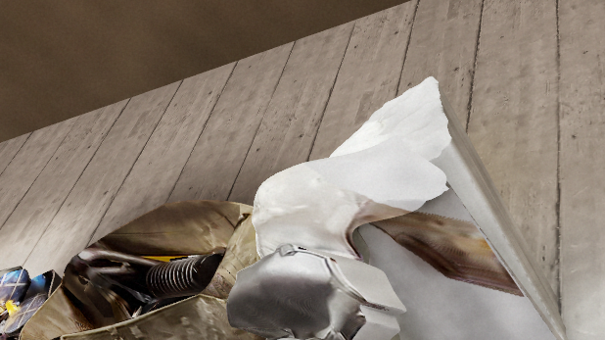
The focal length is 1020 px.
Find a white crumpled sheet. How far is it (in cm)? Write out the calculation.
Pixel: (358, 184)
Opposite edges: (255, 236), (446, 178)
Span in the image = √((446 - 255)² + (236 - 178)²) = 200 px
True span ≈ 23.4 cm
Distance = focal length · true span / span in the image = 1020 · 23.4 / 200 = 119.3 cm
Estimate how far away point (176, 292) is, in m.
1.665
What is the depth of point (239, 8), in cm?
260.7
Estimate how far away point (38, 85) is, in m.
2.856
